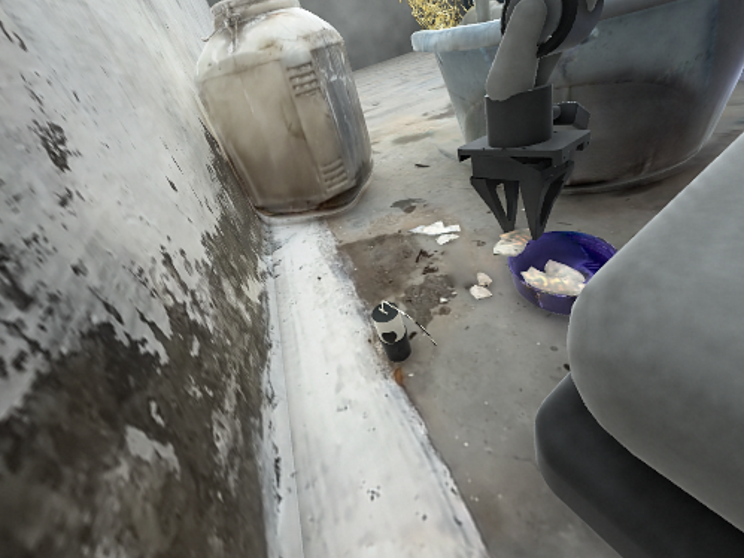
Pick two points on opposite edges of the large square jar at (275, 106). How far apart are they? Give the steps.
True size ≈ 27.4 cm
Opposite edges: (212, 125), (354, 84)
Size in pixels = √((354 − 212)² + (125 − 84)²) = 148 px
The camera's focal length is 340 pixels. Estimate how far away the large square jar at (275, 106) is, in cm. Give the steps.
Distance = focal length × true size ÷ size in pixels = 340 × 27.4 ÷ 148 = 62.9 cm
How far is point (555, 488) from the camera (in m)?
0.173
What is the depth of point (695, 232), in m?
0.129
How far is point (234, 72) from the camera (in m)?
0.542
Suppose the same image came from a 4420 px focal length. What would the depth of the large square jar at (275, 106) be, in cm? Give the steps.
Distance = focal length × true size ÷ size in pixels = 4420 × 27.4 ÷ 148 = 818.3 cm
